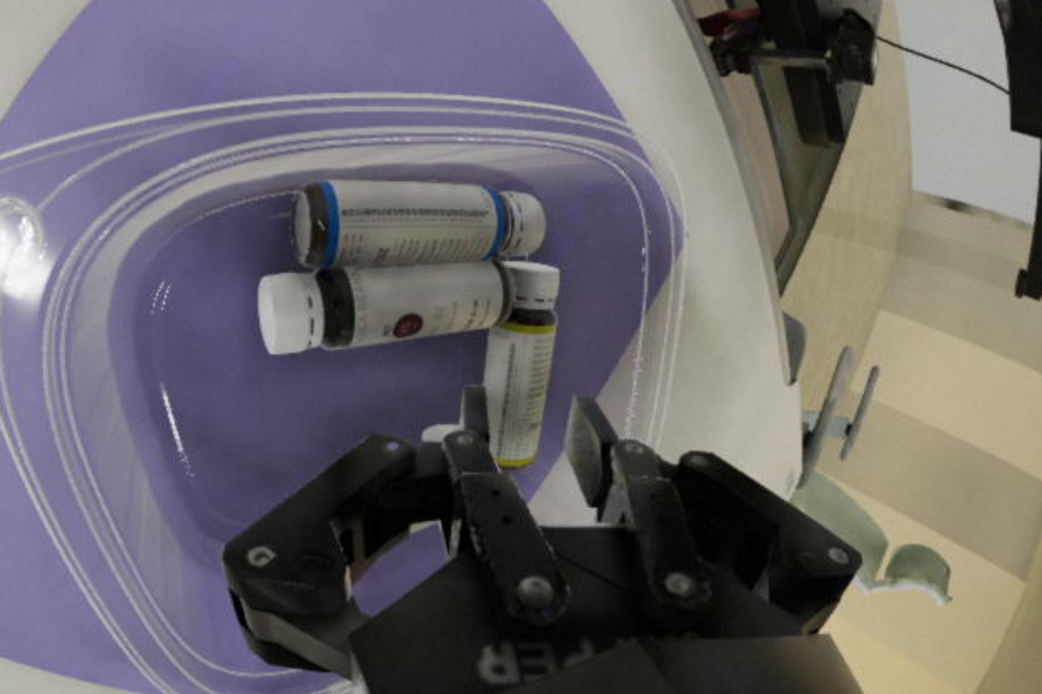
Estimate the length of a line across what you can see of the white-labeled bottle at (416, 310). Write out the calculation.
Real size ≈ 2.2 cm
Endpoints: (413, 263), (418, 337)
Size in pixels = √((418 − 413)² + (337 − 263)²) = 74 px
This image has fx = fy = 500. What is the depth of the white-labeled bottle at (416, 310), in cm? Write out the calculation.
Distance = focal length × real size ÷ size in pixels = 500 × 2.2 ÷ 74 = 14.9 cm
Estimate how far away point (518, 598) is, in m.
0.071
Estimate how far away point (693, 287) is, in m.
0.269
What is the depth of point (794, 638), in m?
0.043
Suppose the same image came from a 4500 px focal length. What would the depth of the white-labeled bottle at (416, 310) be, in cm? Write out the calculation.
Distance = focal length × real size ÷ size in pixels = 4500 × 2.2 ÷ 74 = 133.8 cm
